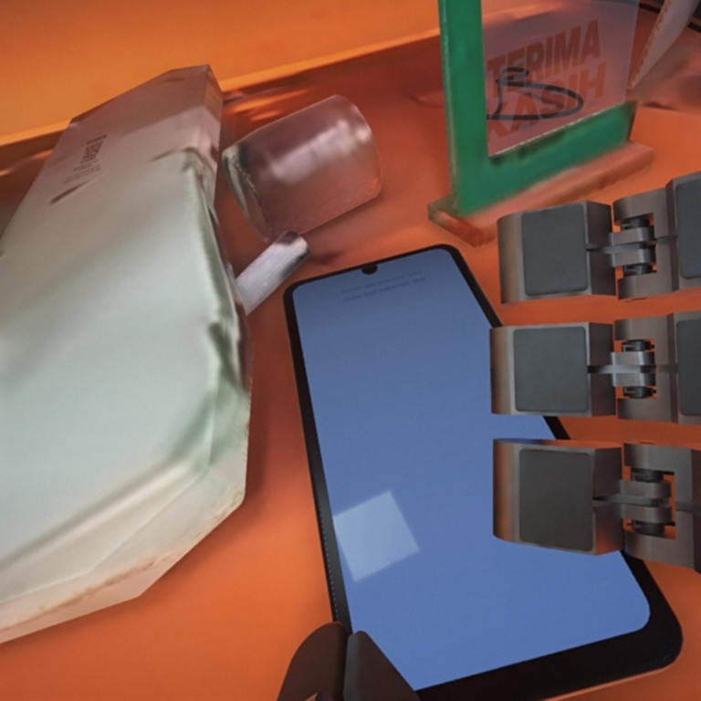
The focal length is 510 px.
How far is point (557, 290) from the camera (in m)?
0.130
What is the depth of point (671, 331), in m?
0.122
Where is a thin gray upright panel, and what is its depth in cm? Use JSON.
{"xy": [677, 17], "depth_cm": 30.3}
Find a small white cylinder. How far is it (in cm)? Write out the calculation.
Pixel: (268, 264)
Edges: (265, 251), (289, 274)
Apparent size = √((289 − 265)² + (274 − 251)²) = 33 px
True size ≈ 1.5 cm
Distance = focal length × true size ÷ apparent size = 510 × 1.5 ÷ 33 = 23.2 cm
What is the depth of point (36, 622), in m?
0.138
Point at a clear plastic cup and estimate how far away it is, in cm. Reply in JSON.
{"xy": [304, 174], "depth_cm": 23.2}
